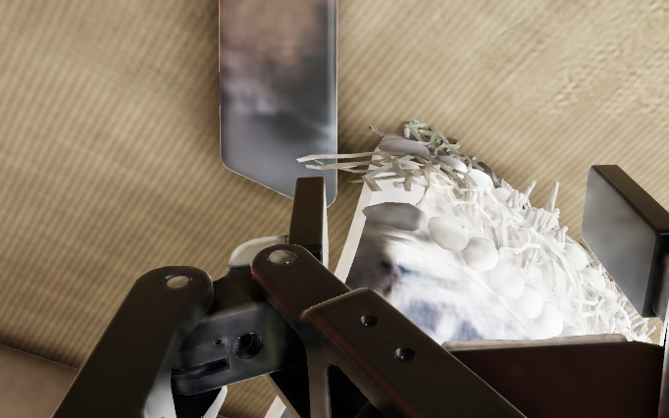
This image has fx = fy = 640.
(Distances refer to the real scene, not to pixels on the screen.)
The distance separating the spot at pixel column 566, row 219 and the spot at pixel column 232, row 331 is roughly 24cm.
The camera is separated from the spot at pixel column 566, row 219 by 31cm.
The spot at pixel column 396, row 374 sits 8cm from the camera.
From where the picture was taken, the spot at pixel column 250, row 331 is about 12cm away.
